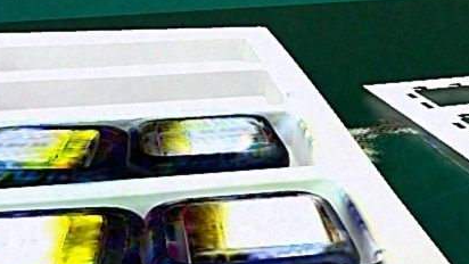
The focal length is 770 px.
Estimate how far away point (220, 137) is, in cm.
23.5
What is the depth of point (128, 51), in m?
0.359
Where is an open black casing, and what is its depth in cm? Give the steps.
Location: (182, 230)
Endpoints: (145, 245), (343, 224)
Span in pixels = sqrt((343 - 145)^2 + (245 - 224)^2) = 199 px
Physical span ≈ 4.6 cm
Distance from the camera = focal length * physical span / span in pixels = 770 * 4.6 / 199 = 17.8 cm
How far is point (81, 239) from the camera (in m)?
0.173
